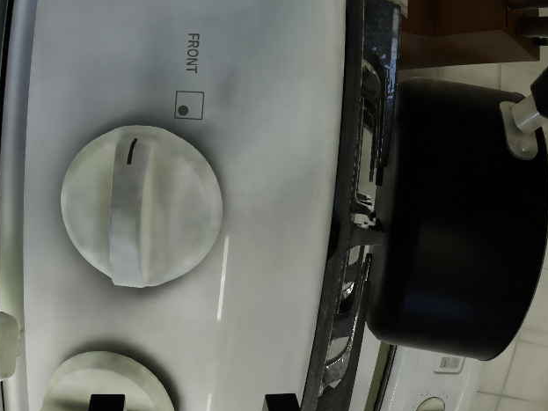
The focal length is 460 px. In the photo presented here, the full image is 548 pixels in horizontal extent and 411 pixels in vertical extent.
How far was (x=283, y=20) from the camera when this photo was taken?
0.157m

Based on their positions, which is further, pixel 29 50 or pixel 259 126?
pixel 29 50

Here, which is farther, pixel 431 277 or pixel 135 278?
pixel 431 277

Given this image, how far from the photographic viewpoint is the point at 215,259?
0.162 m

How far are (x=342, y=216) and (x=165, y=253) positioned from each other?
88 mm

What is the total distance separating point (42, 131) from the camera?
160mm

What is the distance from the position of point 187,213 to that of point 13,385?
5.57 inches

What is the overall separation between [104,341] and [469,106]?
0.221 m

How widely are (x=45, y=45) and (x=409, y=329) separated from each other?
9.13 inches

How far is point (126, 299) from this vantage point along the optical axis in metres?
0.164

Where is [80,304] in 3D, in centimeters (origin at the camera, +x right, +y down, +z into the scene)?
(-7.4, 3.8, 16.5)

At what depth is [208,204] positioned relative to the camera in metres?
0.152

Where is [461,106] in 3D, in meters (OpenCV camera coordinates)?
(0.105, -0.056, 0.243)

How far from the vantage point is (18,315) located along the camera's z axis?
191mm

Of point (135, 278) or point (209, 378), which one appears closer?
point (135, 278)

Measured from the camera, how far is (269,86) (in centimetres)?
15.8

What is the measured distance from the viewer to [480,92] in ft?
0.843

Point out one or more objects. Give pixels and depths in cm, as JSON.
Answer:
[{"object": "black pot", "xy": [449, 224], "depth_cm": 22.3}, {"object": "stove knob", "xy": [135, 221], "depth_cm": 13.2}]
